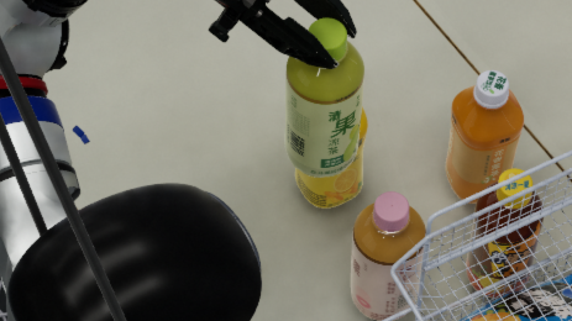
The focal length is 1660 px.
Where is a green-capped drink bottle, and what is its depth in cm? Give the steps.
Position in the image: (314, 99)
Edges: (285, 108), (361, 109)
Size in pixels = sqrt((361 - 285)**2 + (109 - 108)**2) = 76 px
Physical size ~ 5.8 cm
Depth = focal length * physical size / size in pixels = 1660 * 5.8 / 76 = 126.7 cm
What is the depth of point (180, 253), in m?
0.94
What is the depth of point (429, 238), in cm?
128.9
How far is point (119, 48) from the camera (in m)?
1.65
